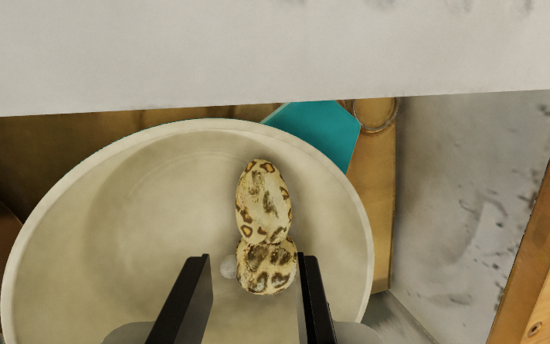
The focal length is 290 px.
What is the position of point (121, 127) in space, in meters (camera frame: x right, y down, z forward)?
(-0.071, -0.020, 0.135)

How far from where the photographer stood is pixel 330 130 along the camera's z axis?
4.18 inches

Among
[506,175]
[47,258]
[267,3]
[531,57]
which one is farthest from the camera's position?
[506,175]

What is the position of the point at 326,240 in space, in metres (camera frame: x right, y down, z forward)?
(0.026, 0.034, 0.144)

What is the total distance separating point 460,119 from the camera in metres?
0.137

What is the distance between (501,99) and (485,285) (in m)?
0.086

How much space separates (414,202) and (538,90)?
84mm

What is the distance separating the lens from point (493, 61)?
0.067 metres

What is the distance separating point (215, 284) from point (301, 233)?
5.6 centimetres

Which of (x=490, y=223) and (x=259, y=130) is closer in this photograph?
(x=259, y=130)

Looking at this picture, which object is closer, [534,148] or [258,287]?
[534,148]

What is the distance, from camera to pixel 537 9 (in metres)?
0.066

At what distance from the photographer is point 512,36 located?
6.6 cm

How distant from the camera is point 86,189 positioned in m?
0.104

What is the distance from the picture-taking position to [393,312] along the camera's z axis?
18.9 centimetres

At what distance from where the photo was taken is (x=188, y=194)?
5.79 inches

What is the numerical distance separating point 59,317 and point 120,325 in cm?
3.5
